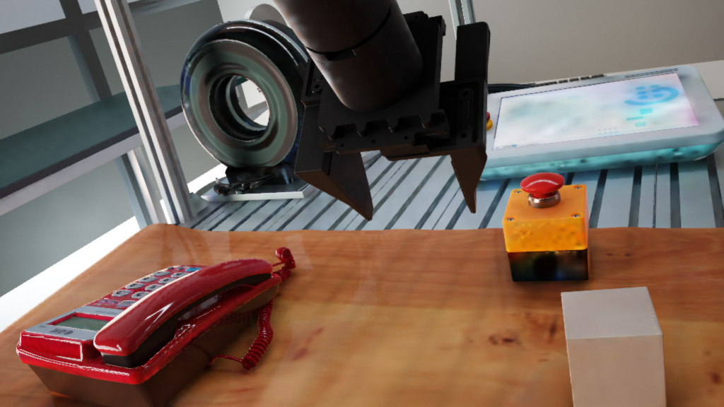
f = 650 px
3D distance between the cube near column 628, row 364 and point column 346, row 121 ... 24 centimetres
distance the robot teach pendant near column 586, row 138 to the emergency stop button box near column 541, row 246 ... 28 centimetres
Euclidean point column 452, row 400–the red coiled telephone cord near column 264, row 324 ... 22 centimetres
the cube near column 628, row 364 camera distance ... 42 centimetres
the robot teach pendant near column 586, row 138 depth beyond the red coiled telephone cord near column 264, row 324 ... 18 centimetres
